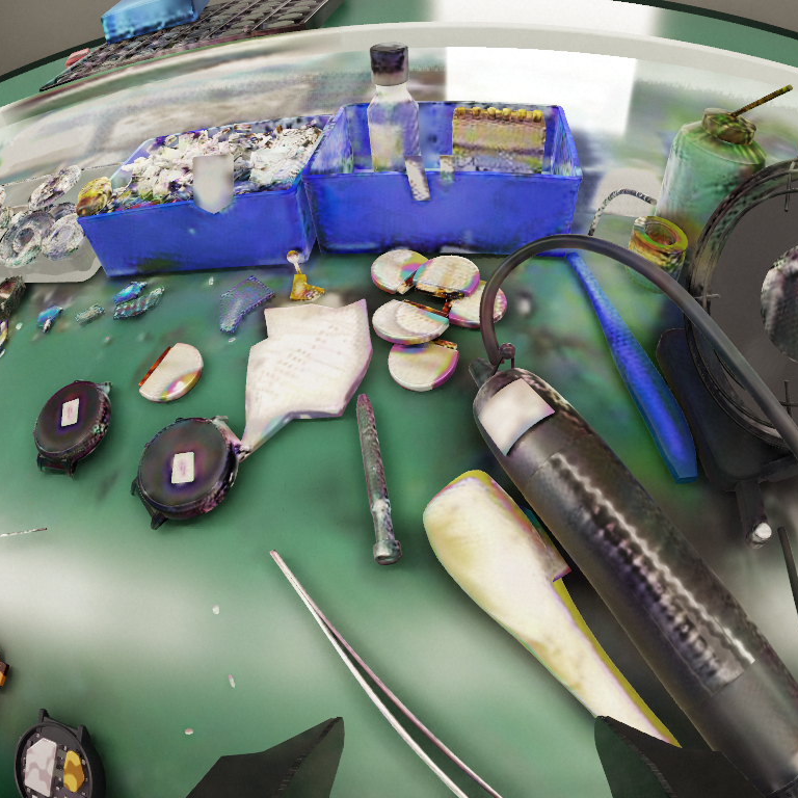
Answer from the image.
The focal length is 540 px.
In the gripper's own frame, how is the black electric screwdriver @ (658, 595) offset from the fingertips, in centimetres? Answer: It's 5.7 cm to the right, 1.7 cm up and 4.6 cm forward in the gripper's frame.
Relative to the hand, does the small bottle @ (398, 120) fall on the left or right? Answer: Easy: left.
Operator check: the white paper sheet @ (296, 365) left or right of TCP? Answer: Easy: left.
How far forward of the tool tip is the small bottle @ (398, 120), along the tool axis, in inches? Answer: I'd say 5.1 in.
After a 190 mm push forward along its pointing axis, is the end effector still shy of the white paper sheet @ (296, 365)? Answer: no
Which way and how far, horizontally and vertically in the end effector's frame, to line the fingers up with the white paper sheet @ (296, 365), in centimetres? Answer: Aligning the claw with the white paper sheet @ (296, 365) in the tool frame takes 7.6 cm to the left and 10.2 cm up.
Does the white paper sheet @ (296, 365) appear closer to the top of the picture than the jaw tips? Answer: Yes.
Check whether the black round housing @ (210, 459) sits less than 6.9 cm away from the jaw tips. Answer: no
